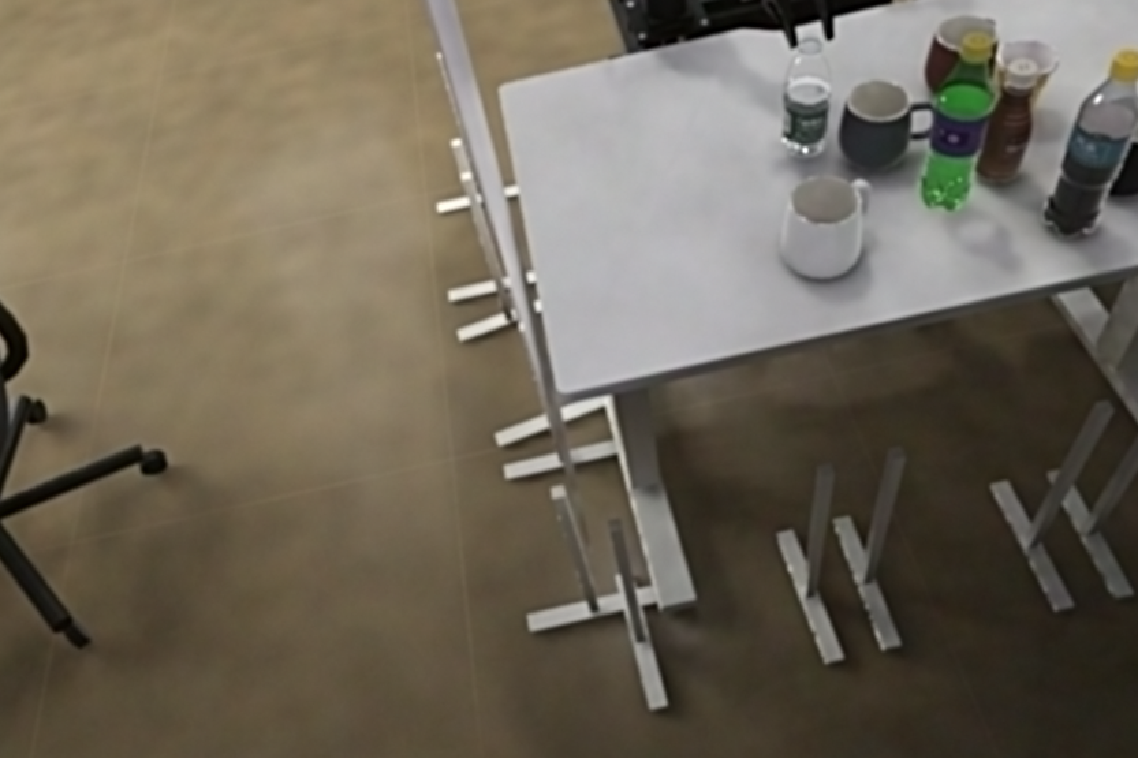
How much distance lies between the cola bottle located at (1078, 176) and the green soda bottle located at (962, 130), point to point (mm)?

137mm

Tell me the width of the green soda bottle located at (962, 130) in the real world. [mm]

59mm

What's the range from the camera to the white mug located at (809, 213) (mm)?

1187mm

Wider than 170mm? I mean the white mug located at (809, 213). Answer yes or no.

no

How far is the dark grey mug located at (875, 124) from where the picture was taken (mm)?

1191mm

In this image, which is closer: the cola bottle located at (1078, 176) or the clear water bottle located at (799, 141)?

the cola bottle

